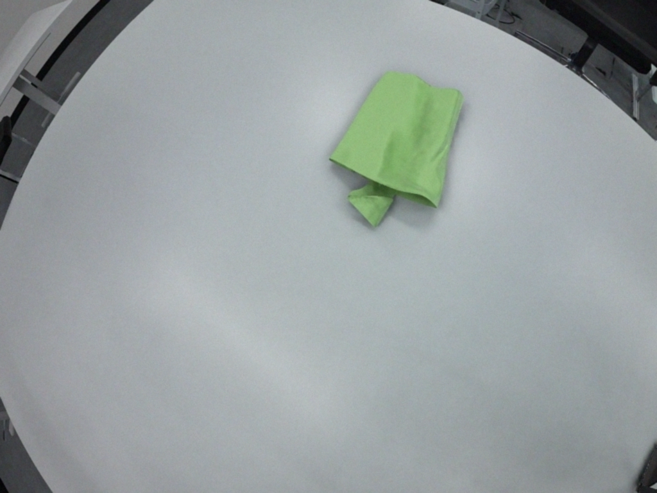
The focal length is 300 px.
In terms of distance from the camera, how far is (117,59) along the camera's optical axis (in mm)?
302

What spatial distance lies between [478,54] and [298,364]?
0.972ft

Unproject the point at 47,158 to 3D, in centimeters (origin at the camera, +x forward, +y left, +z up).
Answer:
(28.9, 41.5, 13.0)

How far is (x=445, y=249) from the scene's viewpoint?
18.2cm

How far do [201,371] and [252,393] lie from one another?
0.140 ft

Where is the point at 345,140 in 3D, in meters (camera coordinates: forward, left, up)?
(0.197, -0.012, 0.073)

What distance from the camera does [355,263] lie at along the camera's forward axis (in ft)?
0.623

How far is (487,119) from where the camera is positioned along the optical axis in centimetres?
19.5

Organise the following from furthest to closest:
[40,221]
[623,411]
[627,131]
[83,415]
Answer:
[40,221], [83,415], [627,131], [623,411]

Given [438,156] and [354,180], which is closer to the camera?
[438,156]

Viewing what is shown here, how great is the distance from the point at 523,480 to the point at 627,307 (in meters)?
0.154

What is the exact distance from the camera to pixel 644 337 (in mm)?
137

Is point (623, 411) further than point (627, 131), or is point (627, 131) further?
point (627, 131)

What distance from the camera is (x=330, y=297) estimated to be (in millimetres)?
188

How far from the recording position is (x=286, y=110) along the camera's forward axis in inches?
8.77

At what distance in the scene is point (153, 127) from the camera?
0.814 ft

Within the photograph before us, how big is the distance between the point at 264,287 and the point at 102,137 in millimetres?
281
